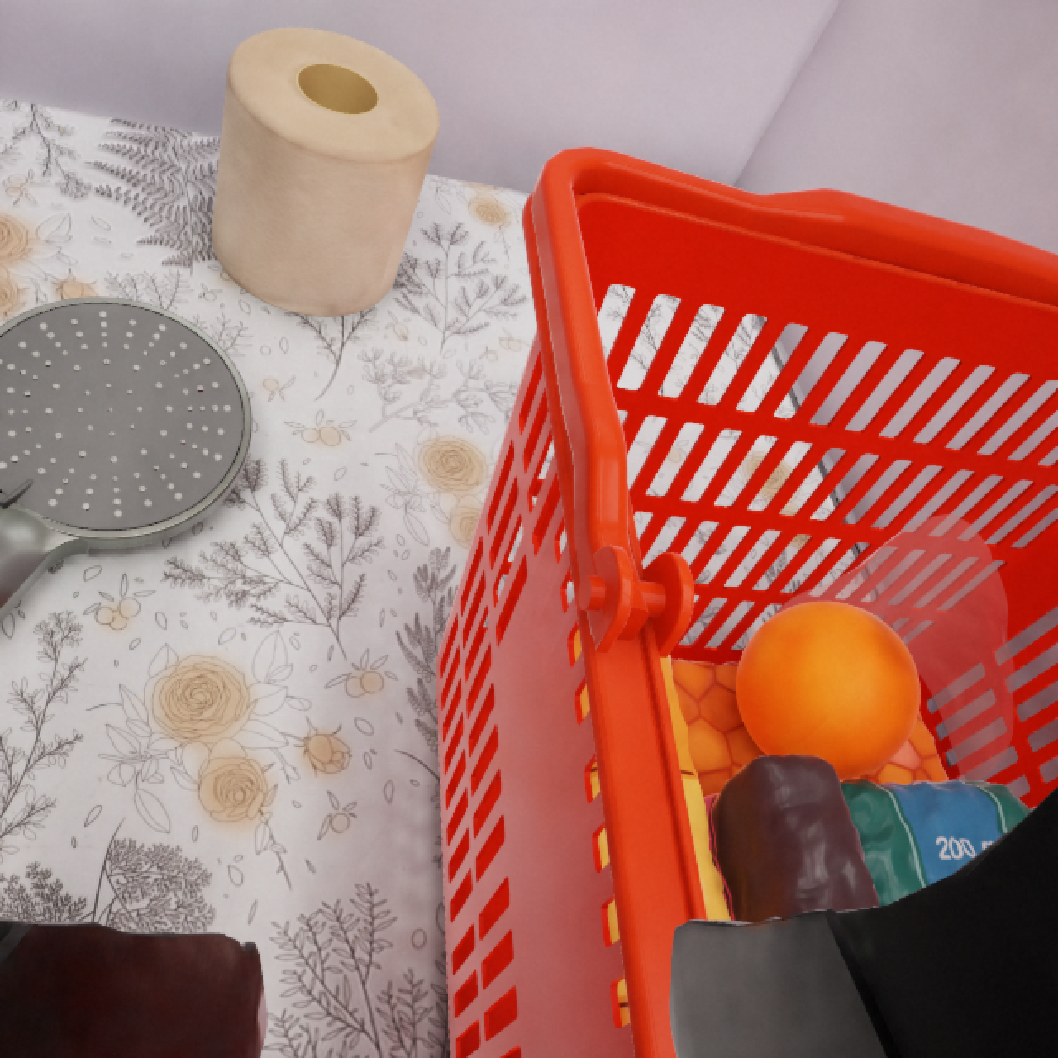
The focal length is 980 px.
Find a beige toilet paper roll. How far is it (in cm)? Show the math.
Position in the image: (343, 233)
Edges: (280, 308), (348, 36)
Size in the image = sqrt((348 - 280)**2 + (308 - 36)**2) = 280 px
Physical size ~ 14.7 cm
Distance = focal length * physical size / size in the image = 980 * 14.7 / 280 = 51.5 cm
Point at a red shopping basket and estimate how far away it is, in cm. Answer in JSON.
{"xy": [896, 266], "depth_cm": 31.4}
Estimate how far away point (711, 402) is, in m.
0.62
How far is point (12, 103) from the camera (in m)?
0.57
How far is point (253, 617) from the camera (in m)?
0.43
